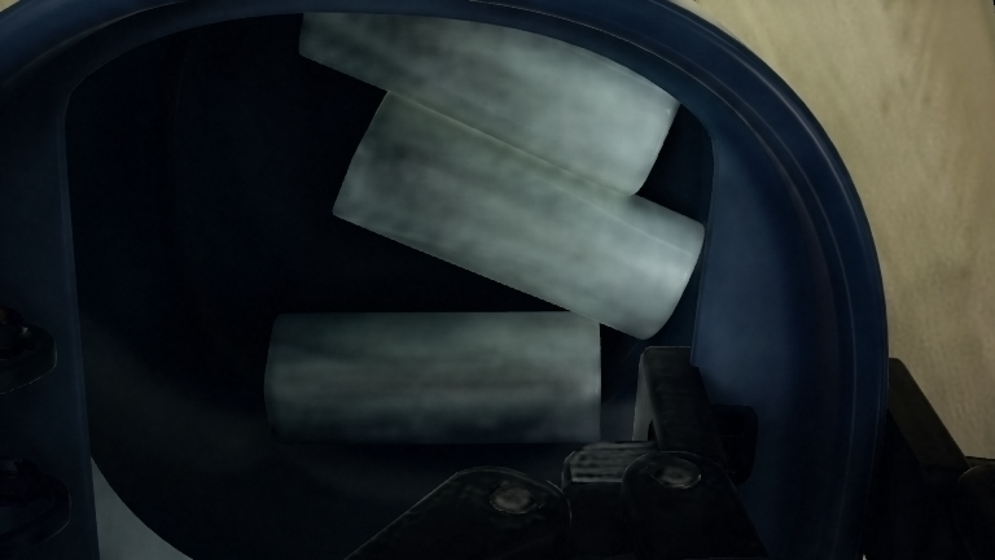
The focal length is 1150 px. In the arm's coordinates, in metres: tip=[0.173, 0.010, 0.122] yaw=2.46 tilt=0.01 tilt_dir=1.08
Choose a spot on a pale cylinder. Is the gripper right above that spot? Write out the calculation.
Pale cylinder: pixel (502, 218)
Spot straight below the gripper: (671, 189)
Error right in the picture ≈ -0.040 m
Error up in the picture ≈ 0.000 m
Picture right, in the arm's axes = (cos(yaw), sin(yaw)) = (cos(2.46), sin(2.46)) = (-0.777, 0.630)
Picture up, in the arm's axes = (-sin(yaw), cos(yaw)) = (-0.630, -0.777)
Move = error right * picture right + error up * picture up = -0.040 * (-0.777, 0.630) + 0.000 * (-0.630, -0.777) = (0.031, -0.025) m
Target = tip + move = (0.173, 0.010) + (0.031, -0.025) = (0.204, -0.015) m
Length of the move = sqrt(0.031^2 + (-0.025)^2) = 0.040 m
Lined up (within 0.02 m)? 0.040 >= 0.02, so no
